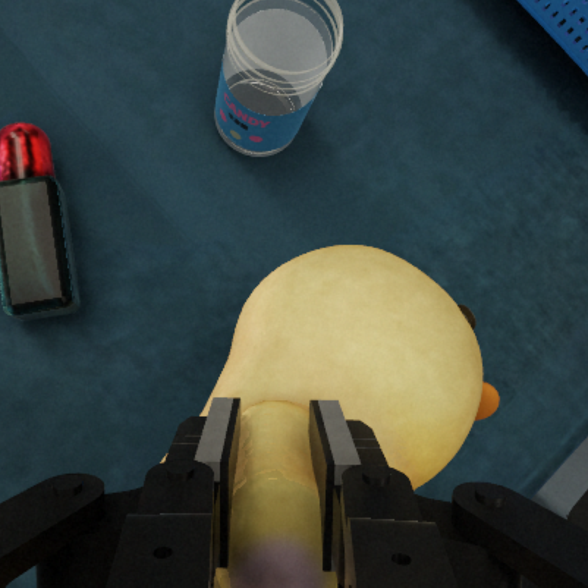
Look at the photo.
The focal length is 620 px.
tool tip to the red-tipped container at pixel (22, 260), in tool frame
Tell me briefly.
Looks like 129mm to the left, 19mm up and 177mm forward.
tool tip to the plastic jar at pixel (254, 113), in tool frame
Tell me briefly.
Looks like 9mm to the left, 95mm up and 198mm forward.
